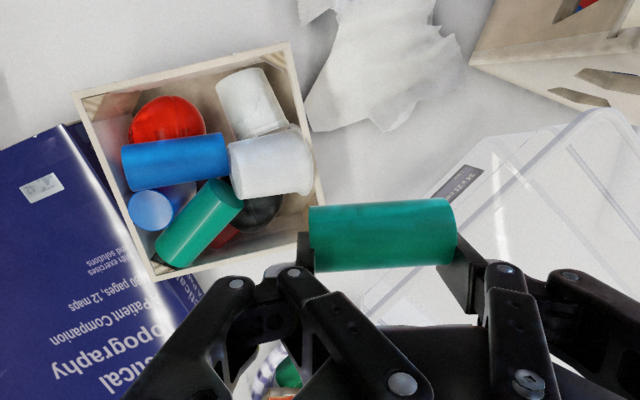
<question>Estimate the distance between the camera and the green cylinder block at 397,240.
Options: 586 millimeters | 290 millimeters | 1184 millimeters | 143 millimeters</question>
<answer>143 millimeters</answer>
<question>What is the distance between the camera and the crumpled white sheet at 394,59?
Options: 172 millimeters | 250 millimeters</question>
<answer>250 millimeters</answer>
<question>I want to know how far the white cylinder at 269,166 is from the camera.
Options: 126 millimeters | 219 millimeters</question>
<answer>219 millimeters</answer>
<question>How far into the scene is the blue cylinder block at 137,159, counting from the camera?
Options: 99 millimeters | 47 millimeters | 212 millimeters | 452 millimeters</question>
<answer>212 millimeters</answer>
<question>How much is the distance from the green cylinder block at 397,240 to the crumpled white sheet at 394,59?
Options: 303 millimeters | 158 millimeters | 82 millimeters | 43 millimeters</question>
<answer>158 millimeters</answer>
